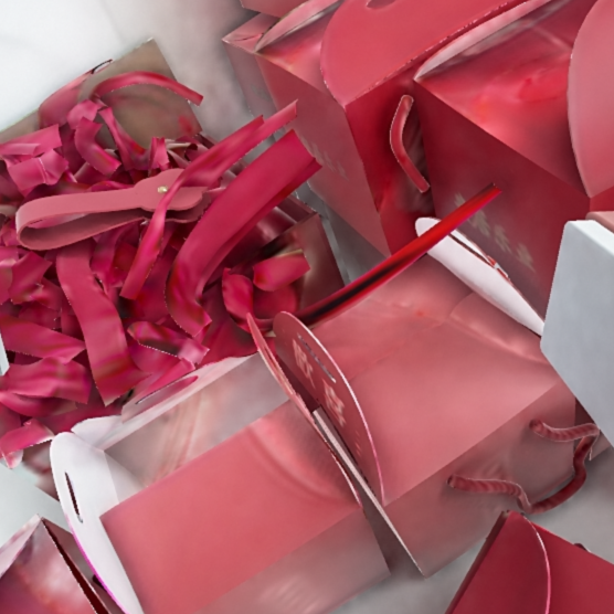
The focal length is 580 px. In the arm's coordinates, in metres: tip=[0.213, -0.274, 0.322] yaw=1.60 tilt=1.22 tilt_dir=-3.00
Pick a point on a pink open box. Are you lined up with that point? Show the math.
Pink open box: at (252, 529)
Where the gripper would land if lowered vertically: below the image
Gap right in the image ≈ -0.059 m
Gap up in the image ≈ 0.030 m
Image right, in the arm's axes = (cos(yaw), sin(yaw)) = (cos(1.60), sin(1.60)) = (-0.029, 1.000)
Image up, in the arm's axes = (-sin(yaw), cos(yaw)) = (-1.000, -0.029)
Move = gap right × image right + gap up × image up = -0.059 × (-0.029, 1.000) + 0.030 × (-1.000, -0.029) = (-0.028, -0.060) m
Goal = tip + move = (0.213, -0.274) + (-0.028, -0.060) = (0.185, -0.334) m
Distance to move = √((-0.028)² + (-0.060)²) = 0.066 m
Lined up (within 0.02 m)? 0.066 ≥ 0.02, so no
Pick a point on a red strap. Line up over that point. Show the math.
Red strap: at (101, 215)
Where the gripper would land if lowered vertically: below the image
Gap right in the image ≈ -0.124 m
Gap up in the image ≈ 0.175 m
Image right, in the arm's axes = (cos(yaw), sin(yaw)) = (cos(1.60), sin(1.60)) = (-0.029, 1.000)
Image up, in the arm's axes = (-sin(yaw), cos(yaw)) = (-1.000, -0.029)
Move = gap right × image right + gap up × image up = -0.124 × (-0.029, 1.000) + 0.175 × (-1.000, -0.029) = (-0.171, -0.129) m
Goal = tip + move = (0.213, -0.274) + (-0.171, -0.129) = (0.042, -0.403) m
Distance to move = √((-0.171)² + (-0.129)²) = 0.214 m
Lined up already (within 0.02 m)? 0.214 ≥ 0.02, so no
